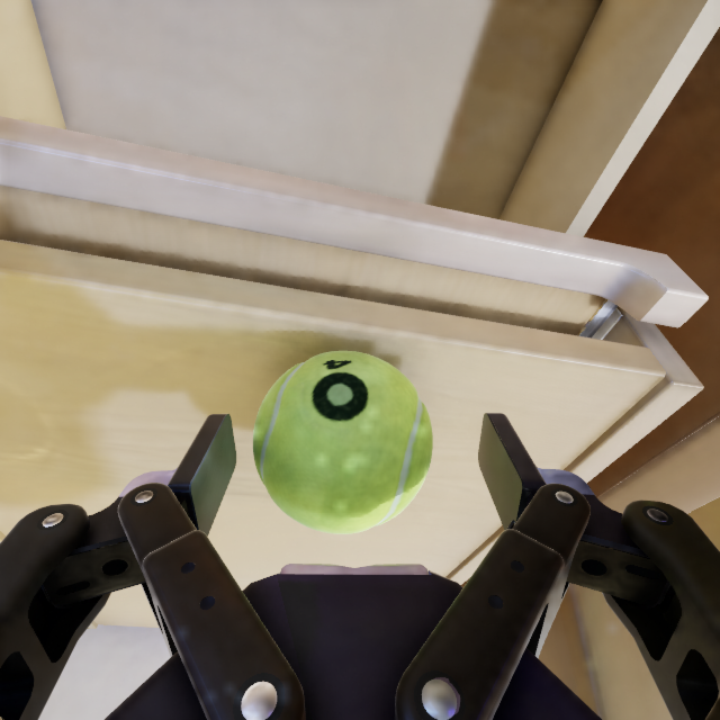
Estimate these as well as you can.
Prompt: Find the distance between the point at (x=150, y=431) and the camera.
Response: 20.9 centimetres.

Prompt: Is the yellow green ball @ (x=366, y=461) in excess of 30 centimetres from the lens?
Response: No.

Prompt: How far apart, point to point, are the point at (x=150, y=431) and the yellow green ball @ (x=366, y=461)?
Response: 14.0 centimetres.

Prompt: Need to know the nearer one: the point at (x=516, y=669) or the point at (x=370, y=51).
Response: The point at (x=516, y=669).

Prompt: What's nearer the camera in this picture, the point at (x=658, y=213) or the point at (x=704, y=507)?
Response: The point at (x=658, y=213).

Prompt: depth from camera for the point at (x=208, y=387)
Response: 18.5 centimetres.

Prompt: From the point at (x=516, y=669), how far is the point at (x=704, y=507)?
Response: 72.4 centimetres.

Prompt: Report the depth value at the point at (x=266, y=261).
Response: 18.9 centimetres.

